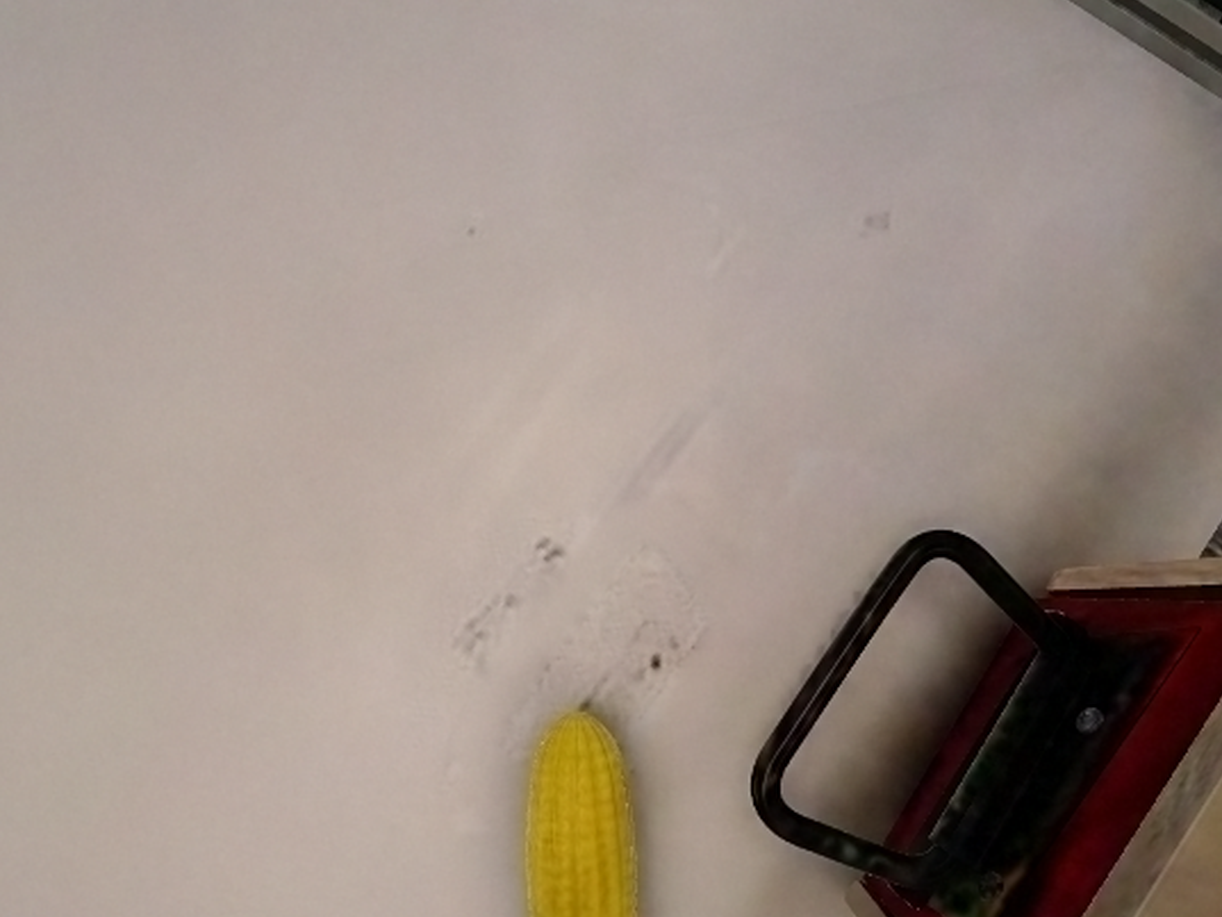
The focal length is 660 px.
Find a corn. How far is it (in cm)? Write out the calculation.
Position in the image: (576, 863)
Opposite edges: (528, 872), (637, 872)
Apparent size = 637 - 528 = 109 px
True size ~ 3.3 cm
Distance from the camera = focal length * true size / apparent size = 660 * 3.3 / 109 = 20.0 cm
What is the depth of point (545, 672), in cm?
23.0
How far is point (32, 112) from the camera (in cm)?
24.4
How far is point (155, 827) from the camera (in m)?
0.224
